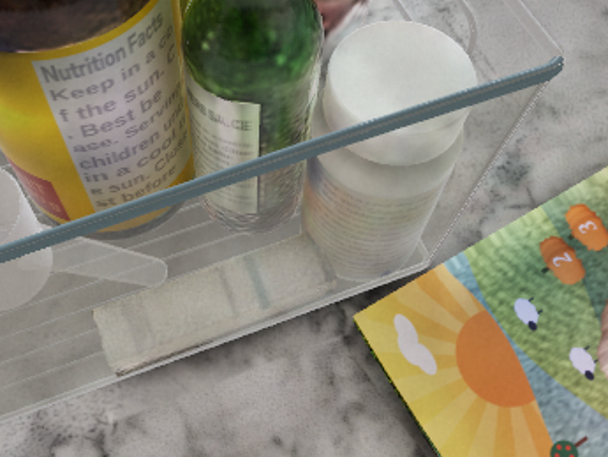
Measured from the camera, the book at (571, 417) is 10.0 inches away.
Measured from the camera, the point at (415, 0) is 14.9 inches away.
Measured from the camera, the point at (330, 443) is 9.8 inches away.
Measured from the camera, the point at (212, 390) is 10.1 inches away.
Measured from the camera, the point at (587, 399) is 10.1 inches away.
